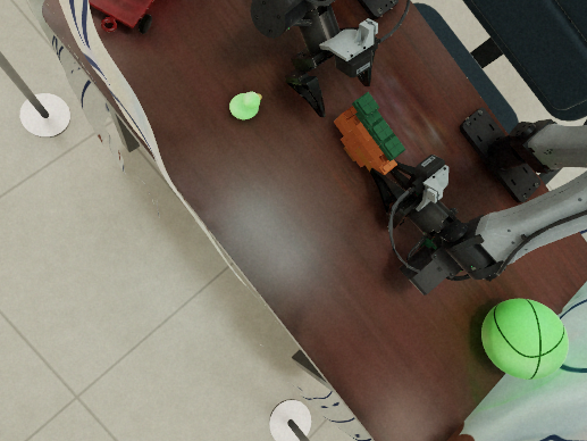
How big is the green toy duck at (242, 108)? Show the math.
Real size ≈ 4.8 cm
Edge pixels: (239, 119), (248, 92)
Size in pixels = √((248 − 239)² + (119 − 92)²) = 28 px
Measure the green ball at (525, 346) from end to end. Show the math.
Real size ≈ 13.2 cm
Edge pixels: (525, 298), (525, 379)
Size in pixels = 379 − 298 = 81 px
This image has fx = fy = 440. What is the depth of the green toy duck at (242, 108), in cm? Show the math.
Depth = focal length × real size / size in pixels = 440 × 4.8 / 28 = 75.4 cm
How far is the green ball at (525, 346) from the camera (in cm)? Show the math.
Depth = focal length × real size / size in pixels = 440 × 13.2 / 81 = 71.7 cm
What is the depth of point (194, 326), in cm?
140.1
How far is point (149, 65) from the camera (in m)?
0.73
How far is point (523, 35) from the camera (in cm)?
108.4
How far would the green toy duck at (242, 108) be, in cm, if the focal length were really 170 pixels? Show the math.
Depth = focal length × real size / size in pixels = 170 × 4.8 / 28 = 29.1 cm
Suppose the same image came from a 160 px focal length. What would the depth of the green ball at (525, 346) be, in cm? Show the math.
Depth = focal length × real size / size in pixels = 160 × 13.2 / 81 = 26.1 cm
